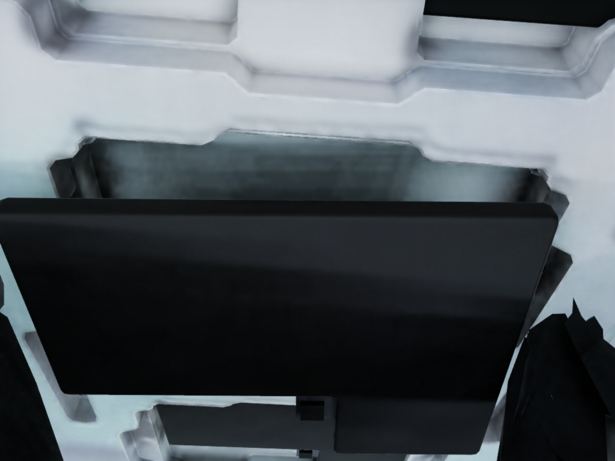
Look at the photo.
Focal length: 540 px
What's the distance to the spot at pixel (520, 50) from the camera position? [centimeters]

8.4 cm

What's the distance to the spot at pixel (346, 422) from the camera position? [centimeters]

10.7 cm

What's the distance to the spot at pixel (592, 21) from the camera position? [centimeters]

7.7 cm

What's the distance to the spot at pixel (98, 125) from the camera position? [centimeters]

8.3 cm

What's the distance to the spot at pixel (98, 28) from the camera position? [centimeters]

8.0 cm

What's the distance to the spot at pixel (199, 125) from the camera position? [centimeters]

8.3 cm

